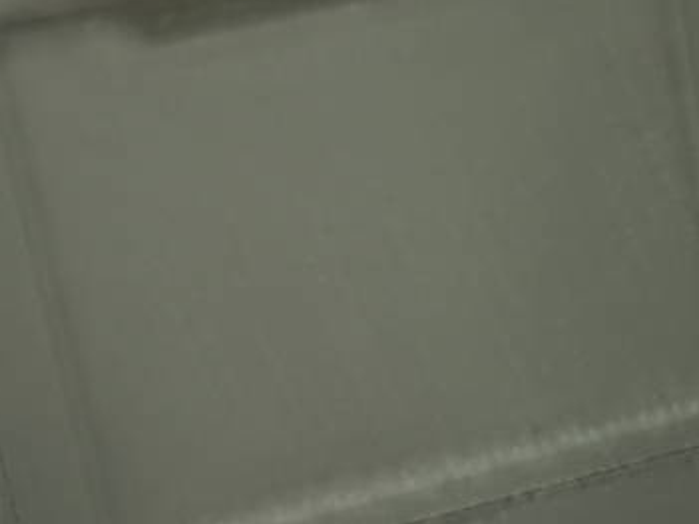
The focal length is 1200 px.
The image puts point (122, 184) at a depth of 15 inches.
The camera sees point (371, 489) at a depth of 16 inches.
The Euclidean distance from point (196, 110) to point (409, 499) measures 6 inches.
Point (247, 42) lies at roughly 15 inches from the camera.
